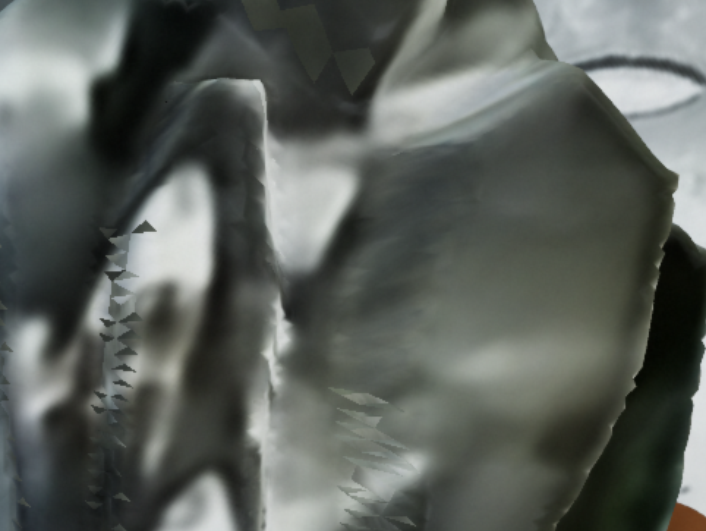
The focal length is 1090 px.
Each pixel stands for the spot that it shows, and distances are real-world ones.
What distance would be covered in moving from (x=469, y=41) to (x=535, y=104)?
0.012 metres

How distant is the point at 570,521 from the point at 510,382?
1.07 inches

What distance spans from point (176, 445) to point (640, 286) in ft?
0.158

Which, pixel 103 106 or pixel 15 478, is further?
pixel 15 478

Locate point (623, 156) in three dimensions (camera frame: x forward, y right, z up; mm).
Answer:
(96, 24, 10)

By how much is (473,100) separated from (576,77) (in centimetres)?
1.3

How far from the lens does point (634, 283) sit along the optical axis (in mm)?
102

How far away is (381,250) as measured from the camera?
110 millimetres

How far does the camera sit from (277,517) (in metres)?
0.122

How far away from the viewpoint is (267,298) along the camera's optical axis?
10.6cm

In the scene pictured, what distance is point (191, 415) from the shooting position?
109 mm

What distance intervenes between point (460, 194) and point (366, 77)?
14 mm

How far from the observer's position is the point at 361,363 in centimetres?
11.3

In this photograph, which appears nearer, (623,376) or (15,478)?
(623,376)

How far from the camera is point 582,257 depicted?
0.332ft

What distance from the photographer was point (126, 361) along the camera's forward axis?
0.356 feet

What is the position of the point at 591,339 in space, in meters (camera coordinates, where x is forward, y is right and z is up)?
(0.103, 0.023, -0.007)

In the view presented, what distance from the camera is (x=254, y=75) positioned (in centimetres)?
10.8

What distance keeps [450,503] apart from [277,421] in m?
0.022

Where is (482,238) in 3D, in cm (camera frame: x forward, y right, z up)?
(10.2, 1.2, 0.3)
